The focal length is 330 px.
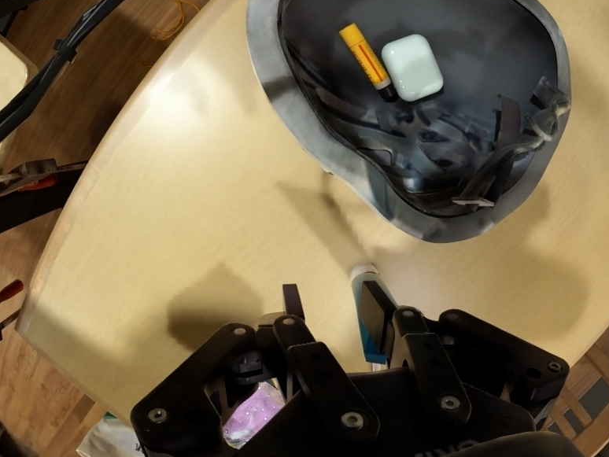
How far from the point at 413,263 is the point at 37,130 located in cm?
143.8

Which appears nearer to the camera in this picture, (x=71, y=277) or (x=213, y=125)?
(x=213, y=125)

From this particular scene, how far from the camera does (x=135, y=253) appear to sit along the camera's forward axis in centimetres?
33.3

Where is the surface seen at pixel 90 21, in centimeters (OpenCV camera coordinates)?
(-6.2, -6.3, 6.9)

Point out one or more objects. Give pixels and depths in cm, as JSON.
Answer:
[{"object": "yellow lip balm", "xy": [366, 55], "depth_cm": 23.3}, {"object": "white rounded case", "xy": [410, 68], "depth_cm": 23.7}]

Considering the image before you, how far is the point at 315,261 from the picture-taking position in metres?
0.339

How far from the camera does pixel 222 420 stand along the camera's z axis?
9.3cm

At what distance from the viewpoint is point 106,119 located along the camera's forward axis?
999 mm

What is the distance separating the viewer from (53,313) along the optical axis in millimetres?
358

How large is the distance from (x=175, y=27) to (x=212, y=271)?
99.3cm

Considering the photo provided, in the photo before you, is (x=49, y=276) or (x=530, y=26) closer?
(x=530, y=26)

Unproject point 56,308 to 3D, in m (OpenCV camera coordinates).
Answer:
(-0.344, 0.113, 0.356)

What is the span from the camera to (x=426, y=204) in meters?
0.237

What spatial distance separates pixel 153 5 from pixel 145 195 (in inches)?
39.78

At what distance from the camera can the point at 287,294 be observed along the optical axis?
0.149 m

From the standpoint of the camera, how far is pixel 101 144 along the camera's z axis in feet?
0.976

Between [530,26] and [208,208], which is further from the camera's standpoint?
[208,208]

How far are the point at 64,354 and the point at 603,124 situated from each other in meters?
0.838
